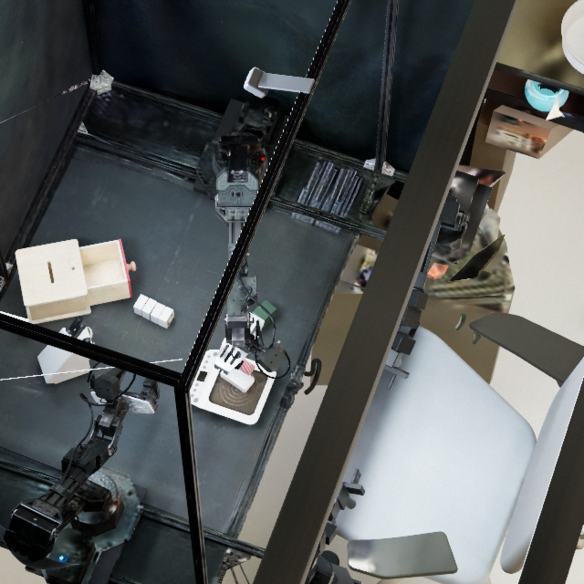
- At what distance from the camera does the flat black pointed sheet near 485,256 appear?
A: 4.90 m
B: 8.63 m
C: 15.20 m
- A
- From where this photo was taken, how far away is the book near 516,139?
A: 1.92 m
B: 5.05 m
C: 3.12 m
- B
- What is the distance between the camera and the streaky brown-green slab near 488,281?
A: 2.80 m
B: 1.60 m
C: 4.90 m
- C
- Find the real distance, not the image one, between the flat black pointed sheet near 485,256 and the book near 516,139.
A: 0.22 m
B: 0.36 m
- B
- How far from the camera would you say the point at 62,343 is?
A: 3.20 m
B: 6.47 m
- A
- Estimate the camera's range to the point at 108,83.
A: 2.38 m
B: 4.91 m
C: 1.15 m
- B
